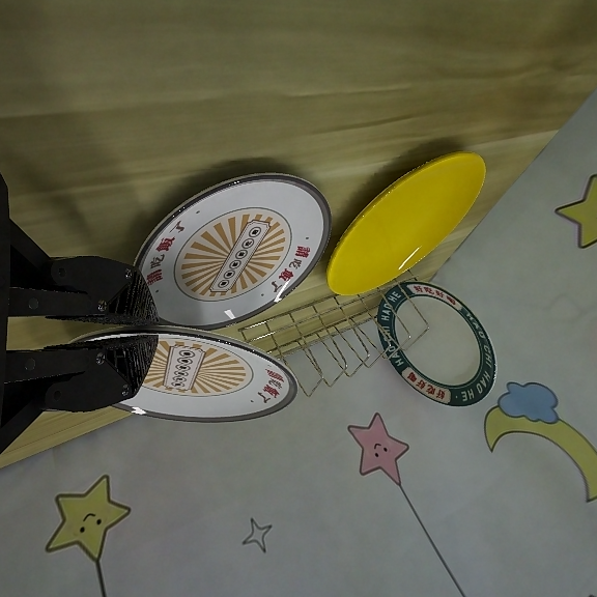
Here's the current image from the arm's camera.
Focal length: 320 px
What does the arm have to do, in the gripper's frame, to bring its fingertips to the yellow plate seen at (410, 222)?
right: 22.5 centimetres / up: 12.5 centimetres / forward: 18.8 centimetres

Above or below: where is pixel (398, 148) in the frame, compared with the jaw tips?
above

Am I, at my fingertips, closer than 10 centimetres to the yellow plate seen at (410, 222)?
no

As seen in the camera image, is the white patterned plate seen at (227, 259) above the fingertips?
yes

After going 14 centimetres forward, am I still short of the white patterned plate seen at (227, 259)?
no

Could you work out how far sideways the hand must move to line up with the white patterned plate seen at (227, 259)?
right: 3.1 centimetres

